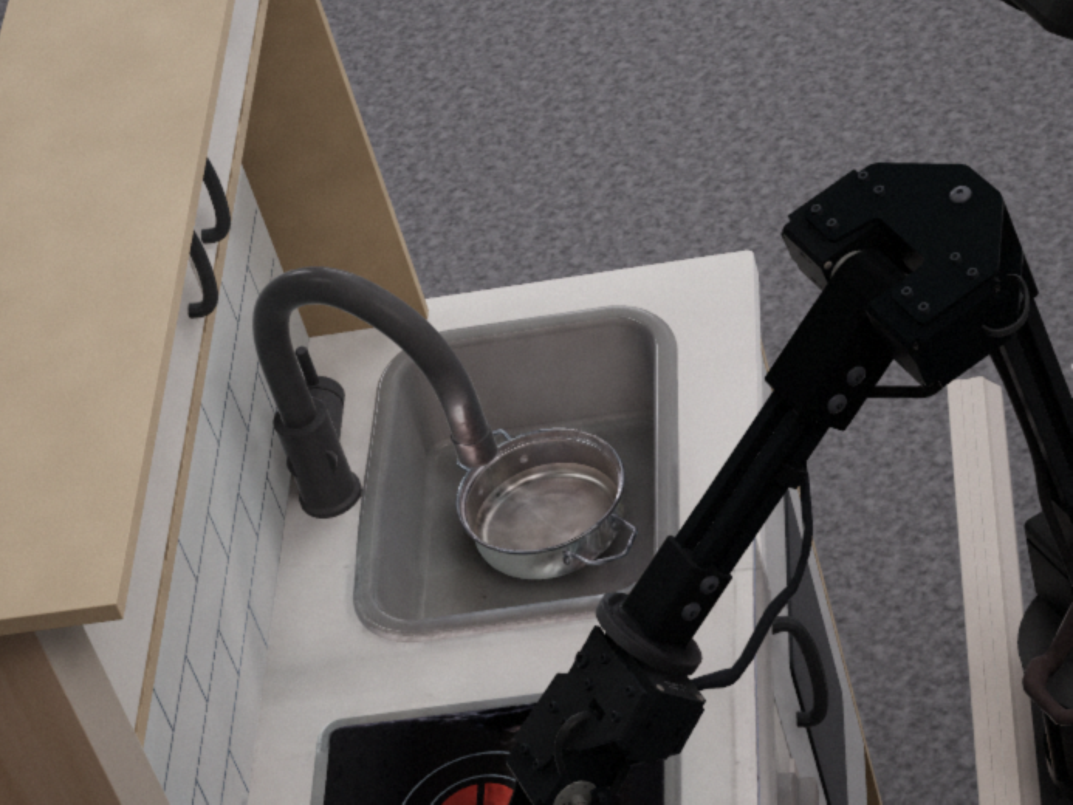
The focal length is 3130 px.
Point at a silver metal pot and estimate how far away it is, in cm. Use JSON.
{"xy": [578, 480], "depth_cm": 186.2}
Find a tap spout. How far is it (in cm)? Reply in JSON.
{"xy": [291, 290], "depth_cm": 167.4}
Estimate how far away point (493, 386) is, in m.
1.894
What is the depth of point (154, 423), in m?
1.243
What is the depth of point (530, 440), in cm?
186.1
